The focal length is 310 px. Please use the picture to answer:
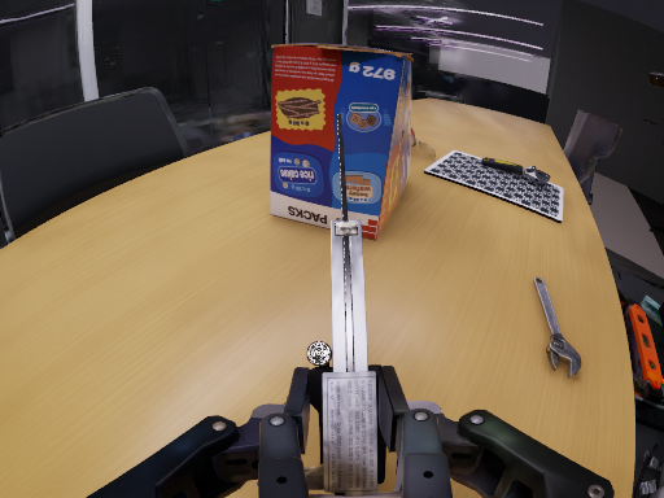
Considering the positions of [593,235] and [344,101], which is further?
[593,235]

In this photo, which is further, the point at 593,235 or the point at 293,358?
the point at 593,235

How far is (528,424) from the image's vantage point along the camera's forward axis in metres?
0.180

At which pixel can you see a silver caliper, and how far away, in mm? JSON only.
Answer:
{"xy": [353, 391], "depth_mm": 126}

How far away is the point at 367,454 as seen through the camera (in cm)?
11.5

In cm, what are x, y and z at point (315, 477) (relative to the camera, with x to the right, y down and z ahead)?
(-0.7, 10.4, 11.2)

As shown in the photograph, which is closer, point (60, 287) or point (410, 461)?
point (410, 461)

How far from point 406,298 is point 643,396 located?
398 millimetres

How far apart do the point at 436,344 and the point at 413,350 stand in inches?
0.94

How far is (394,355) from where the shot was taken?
0.246 metres

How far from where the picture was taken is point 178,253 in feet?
1.172

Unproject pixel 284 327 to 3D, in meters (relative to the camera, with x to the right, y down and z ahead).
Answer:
(-0.043, 0.071, 0.270)

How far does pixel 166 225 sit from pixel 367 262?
11.83 inches

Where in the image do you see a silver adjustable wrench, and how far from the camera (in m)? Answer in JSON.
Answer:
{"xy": [557, 349], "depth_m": 0.227}

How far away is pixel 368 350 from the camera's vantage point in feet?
0.821

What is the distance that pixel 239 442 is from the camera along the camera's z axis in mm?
81

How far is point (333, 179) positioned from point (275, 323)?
0.176 meters

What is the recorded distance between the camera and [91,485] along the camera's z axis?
123 millimetres

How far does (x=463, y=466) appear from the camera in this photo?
0.256 feet
